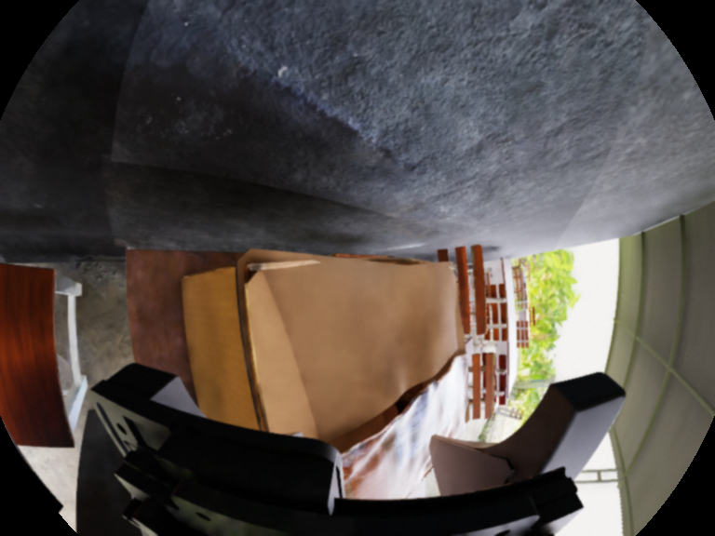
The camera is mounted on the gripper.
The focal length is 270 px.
quick check: the brown slat located at 482,329 or the point at 190,277 closer to cam? Answer: The point at 190,277.
quick check: the point at 400,316 or the point at 452,356 closer to cam? Answer: The point at 400,316.
quick check: the point at 383,437 or the point at 328,488 closer to cam? Answer: The point at 328,488.
